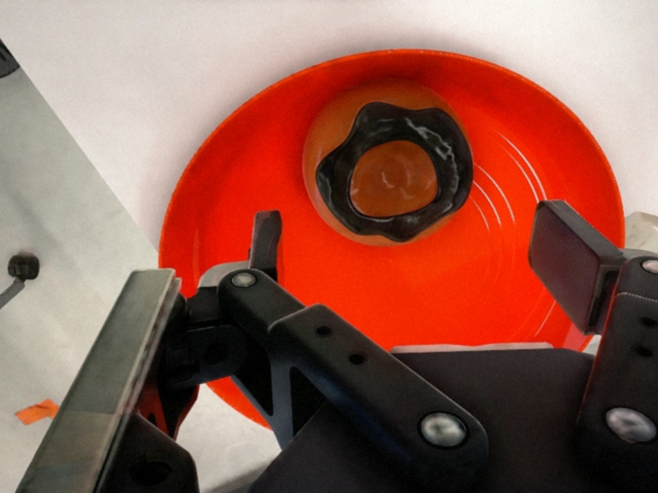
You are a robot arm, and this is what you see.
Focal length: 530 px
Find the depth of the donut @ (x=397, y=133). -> 178 millimetres.
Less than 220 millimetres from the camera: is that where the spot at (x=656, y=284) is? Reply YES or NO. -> YES.
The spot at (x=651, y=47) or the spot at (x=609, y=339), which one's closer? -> The spot at (x=609, y=339).
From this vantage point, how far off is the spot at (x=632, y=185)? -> 223 millimetres.
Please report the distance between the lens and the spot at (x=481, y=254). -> 231 millimetres.
